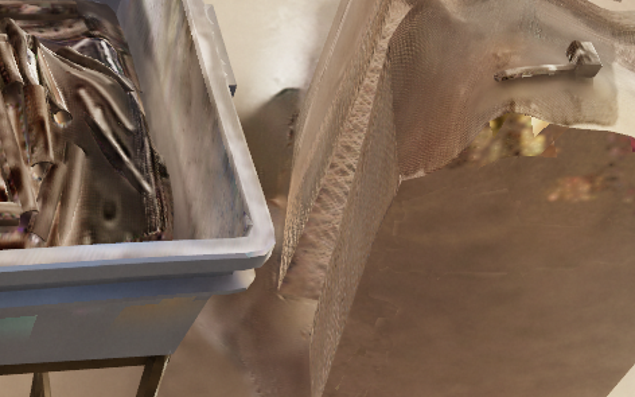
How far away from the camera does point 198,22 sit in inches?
29.90

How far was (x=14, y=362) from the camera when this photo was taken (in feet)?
2.388

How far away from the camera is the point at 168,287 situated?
0.663 meters

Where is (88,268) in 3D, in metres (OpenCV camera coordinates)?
(-0.118, 0.036, 0.616)

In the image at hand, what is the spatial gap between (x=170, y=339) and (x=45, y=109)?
165 mm

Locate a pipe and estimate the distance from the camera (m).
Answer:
[0,217], 0.712 m

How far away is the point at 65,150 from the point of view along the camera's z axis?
76.1 cm

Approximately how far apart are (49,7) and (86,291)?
304 mm

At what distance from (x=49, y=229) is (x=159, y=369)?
0.118 meters

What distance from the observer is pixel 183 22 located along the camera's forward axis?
2.525 feet

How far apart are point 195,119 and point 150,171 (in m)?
0.063

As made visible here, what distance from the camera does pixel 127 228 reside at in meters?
0.749

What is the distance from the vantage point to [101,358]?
748 mm

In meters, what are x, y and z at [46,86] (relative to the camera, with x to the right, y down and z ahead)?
(-0.177, -0.073, 0.780)

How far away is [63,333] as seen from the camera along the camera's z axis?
2.309ft

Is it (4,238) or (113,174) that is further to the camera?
(113,174)

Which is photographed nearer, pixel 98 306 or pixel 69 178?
pixel 98 306

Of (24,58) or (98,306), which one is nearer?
(98,306)
